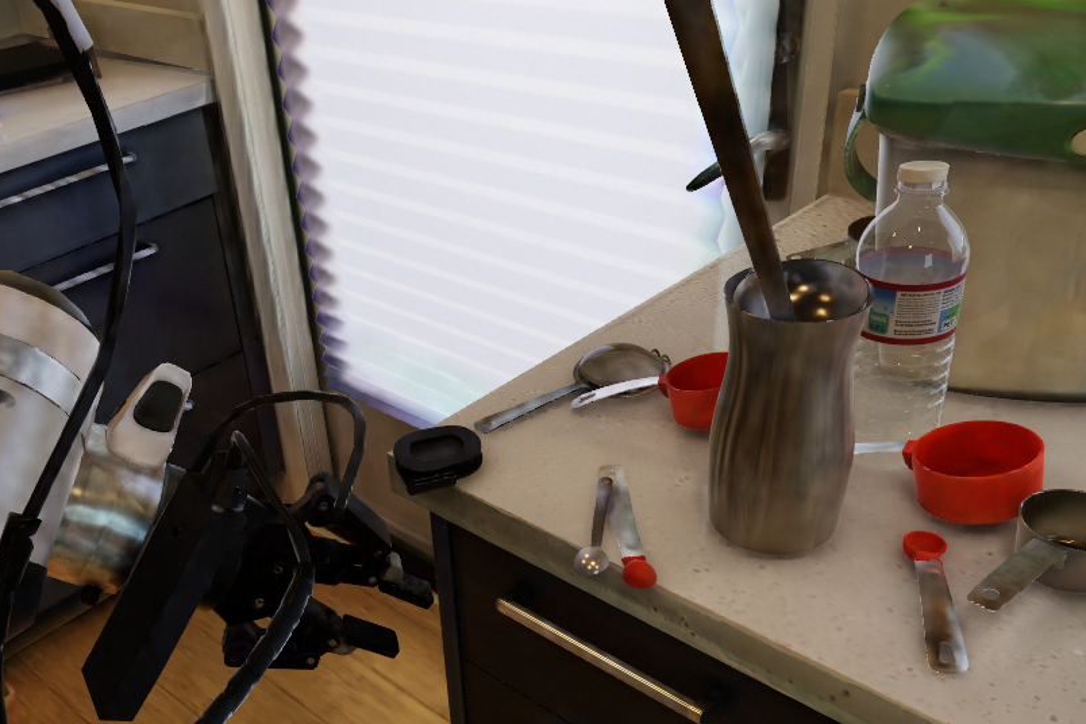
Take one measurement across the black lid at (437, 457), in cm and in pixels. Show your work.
Actual size ≈ 6.4 cm
Edges: (395, 468), (482, 447)
Size in the image = √((482 − 395)² + (468 − 447)²) = 89 px
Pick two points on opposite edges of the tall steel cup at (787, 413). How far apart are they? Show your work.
Actual size ≈ 7.9 cm
Edges: (716, 405), (856, 422)
Size in the image = √((856 − 716)² + (422 − 405)²) = 141 px
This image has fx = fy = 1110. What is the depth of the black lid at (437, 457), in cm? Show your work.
Distance = focal length × actual size ÷ size in the image = 1110 × 6.4 ÷ 89 = 79.8 cm
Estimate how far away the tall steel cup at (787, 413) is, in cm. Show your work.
Distance = focal length × actual size ÷ size in the image = 1110 × 7.9 ÷ 141 = 62.2 cm
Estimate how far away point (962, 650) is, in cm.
59.5
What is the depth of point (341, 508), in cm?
42.3
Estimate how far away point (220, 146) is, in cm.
193.7
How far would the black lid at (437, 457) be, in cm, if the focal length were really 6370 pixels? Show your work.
Distance = focal length × actual size ÷ size in the image = 6370 × 6.4 ÷ 89 = 458.1 cm
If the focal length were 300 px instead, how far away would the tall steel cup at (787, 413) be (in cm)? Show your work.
Distance = focal length × actual size ÷ size in the image = 300 × 7.9 ÷ 141 = 16.8 cm
